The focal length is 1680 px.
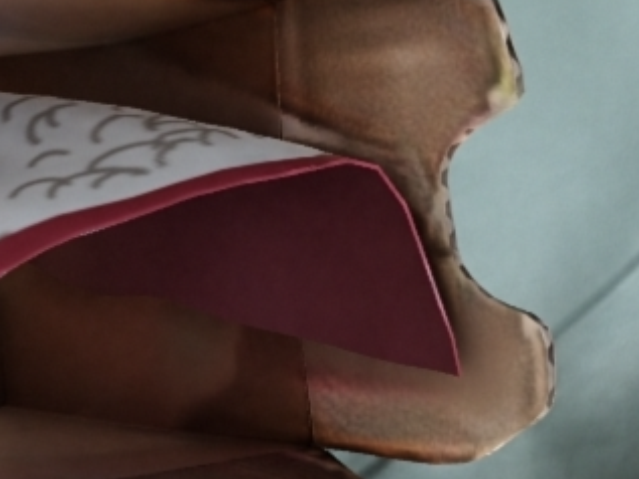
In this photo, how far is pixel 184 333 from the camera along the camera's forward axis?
39.8cm

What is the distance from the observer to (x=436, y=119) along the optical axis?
339mm

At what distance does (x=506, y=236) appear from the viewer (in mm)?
604

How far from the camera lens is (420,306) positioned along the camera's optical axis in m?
0.335

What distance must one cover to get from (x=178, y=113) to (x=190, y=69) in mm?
11

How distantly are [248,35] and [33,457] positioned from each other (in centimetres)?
10.4

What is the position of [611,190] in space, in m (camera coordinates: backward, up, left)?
(-0.641, 0.018, -0.110)

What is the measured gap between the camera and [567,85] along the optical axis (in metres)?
0.626

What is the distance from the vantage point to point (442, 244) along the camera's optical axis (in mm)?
344

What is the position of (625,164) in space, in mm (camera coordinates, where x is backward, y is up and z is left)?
(-646, 29, -116)

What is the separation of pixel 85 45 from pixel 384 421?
12.6 centimetres

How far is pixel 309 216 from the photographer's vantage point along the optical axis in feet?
1.148

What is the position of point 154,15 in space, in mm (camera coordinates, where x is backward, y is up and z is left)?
(-369, 49, 36)

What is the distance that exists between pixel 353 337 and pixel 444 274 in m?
0.023

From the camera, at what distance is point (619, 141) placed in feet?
2.113

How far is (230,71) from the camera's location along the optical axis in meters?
0.376
